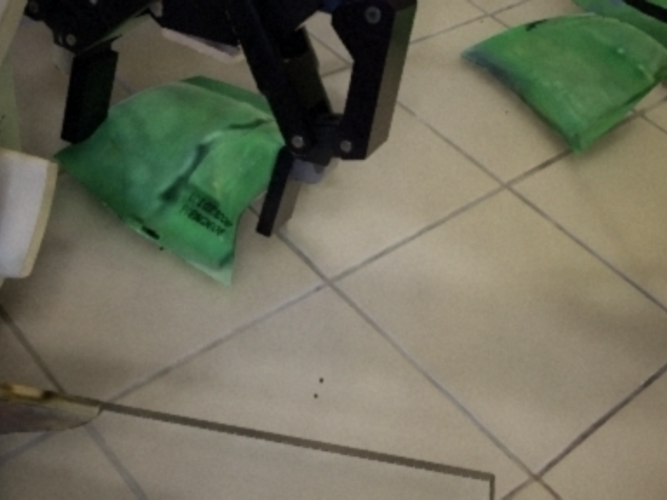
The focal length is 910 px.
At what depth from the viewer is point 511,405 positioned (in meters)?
0.338

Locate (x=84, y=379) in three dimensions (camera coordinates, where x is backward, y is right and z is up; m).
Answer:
(-0.320, -0.087, -0.045)

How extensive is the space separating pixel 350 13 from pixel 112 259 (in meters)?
0.136

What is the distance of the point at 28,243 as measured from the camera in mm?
275

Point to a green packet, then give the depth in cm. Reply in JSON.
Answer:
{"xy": [217, 138], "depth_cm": 38.3}

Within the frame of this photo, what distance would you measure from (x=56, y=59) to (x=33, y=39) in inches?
4.04

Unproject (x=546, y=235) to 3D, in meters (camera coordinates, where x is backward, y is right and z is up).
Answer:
(-0.408, 0.096, 0.007)

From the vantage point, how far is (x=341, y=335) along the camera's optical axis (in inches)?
13.78

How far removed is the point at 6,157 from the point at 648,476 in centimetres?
24.2

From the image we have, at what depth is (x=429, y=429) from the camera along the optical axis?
0.325 m

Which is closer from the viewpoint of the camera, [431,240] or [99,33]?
[99,33]

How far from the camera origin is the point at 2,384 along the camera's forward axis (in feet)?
0.914

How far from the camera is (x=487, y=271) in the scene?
386 mm

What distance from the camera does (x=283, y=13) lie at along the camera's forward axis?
32.3cm

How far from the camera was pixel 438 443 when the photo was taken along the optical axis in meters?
0.321

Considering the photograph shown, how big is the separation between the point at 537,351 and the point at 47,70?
0.266m

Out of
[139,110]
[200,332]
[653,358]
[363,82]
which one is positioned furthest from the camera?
[139,110]

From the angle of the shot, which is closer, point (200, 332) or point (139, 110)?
point (200, 332)
